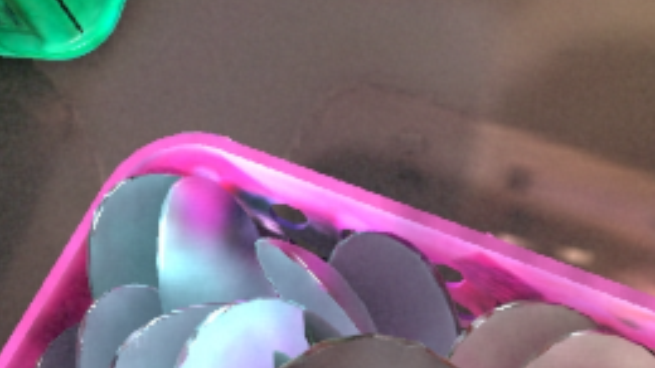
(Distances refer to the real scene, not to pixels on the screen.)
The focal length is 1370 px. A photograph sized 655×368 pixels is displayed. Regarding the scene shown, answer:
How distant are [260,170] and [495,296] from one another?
49mm

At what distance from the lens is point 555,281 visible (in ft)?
0.750

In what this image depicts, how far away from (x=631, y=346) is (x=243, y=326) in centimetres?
6.8

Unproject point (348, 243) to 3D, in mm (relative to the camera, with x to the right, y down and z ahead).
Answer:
(4, 11, 259)

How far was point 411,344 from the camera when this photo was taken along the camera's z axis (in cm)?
10.9

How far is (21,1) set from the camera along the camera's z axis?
0.457 m

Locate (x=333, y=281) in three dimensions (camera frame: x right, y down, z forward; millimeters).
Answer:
(1, 17, 235)

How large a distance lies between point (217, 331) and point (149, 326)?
0.012m

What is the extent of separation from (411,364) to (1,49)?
39.4 centimetres

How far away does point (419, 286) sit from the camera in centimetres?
25.7

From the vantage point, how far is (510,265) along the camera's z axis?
0.233m

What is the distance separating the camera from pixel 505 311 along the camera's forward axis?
222mm

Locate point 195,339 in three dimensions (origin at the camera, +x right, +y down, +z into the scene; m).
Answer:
(-0.022, 0.026, 0.226)

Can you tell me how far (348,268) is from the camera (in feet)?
0.881

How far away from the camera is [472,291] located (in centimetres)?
25.6

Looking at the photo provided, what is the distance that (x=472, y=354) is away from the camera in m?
0.233
